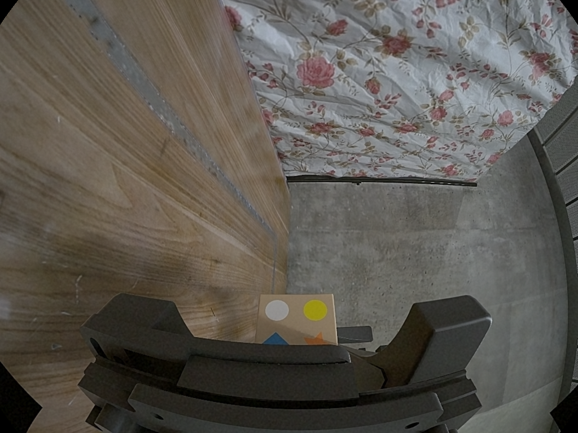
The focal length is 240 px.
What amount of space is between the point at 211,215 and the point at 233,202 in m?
0.083

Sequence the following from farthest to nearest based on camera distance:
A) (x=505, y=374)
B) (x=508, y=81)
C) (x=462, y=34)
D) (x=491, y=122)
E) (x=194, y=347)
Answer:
(x=505, y=374)
(x=491, y=122)
(x=508, y=81)
(x=462, y=34)
(x=194, y=347)

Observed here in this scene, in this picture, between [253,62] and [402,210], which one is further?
[402,210]

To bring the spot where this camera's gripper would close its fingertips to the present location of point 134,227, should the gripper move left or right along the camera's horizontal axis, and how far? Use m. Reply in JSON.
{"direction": "left", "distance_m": 0.132}

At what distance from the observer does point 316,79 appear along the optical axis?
455 mm

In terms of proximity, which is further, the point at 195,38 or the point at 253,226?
the point at 253,226

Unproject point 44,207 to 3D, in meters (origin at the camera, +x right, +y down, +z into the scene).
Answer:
(-0.142, -0.005, 0.087)

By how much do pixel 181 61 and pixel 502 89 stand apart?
682mm

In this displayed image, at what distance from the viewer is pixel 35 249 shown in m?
0.079

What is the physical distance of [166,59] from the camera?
0.186 metres

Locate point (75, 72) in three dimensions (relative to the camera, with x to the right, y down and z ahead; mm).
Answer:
(-142, -96, 92)

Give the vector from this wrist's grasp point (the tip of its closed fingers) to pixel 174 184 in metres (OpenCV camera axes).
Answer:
(-0.123, -0.122, 0.086)

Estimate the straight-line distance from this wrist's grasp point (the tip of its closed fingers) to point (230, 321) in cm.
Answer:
25.7

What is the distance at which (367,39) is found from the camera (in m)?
0.348

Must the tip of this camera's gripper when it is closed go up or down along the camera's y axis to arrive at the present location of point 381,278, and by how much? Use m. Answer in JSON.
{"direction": "down", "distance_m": 0.150}

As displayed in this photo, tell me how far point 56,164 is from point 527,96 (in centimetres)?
83.9

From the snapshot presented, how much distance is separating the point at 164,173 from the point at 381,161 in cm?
73.8

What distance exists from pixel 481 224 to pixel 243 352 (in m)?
1.204

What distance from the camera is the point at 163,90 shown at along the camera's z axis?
0.633 feet

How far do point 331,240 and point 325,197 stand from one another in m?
0.192

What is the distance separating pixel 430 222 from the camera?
89.6 centimetres

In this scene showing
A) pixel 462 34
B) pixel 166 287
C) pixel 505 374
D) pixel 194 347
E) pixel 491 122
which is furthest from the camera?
pixel 505 374

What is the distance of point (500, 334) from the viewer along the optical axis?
0.659m

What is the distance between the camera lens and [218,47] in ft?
0.970

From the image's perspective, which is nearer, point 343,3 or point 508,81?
point 343,3

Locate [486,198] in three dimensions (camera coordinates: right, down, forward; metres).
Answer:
(0.958, -0.086, 0.879)

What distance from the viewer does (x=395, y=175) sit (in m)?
0.865
